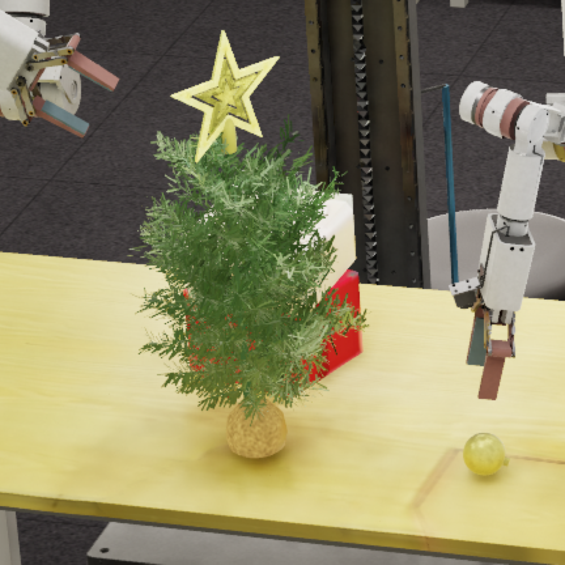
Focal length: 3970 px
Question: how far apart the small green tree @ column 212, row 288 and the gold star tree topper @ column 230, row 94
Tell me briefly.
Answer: Best guess: 0.2 m.

